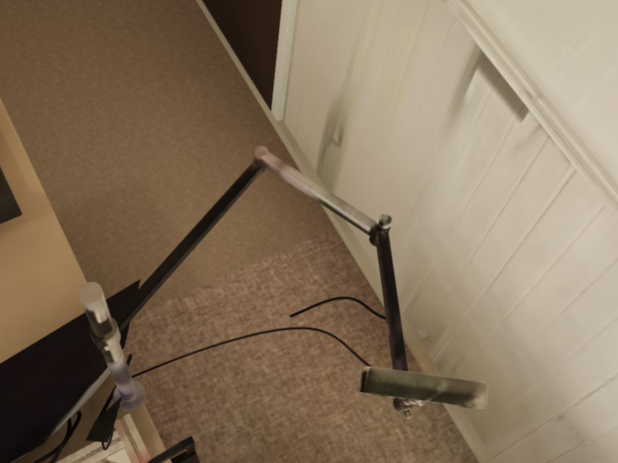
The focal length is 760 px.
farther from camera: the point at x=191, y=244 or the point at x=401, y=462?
the point at x=401, y=462
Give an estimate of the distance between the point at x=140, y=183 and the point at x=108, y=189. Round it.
about 0.1 meters
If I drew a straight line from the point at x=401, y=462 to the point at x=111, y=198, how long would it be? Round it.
about 1.3 meters
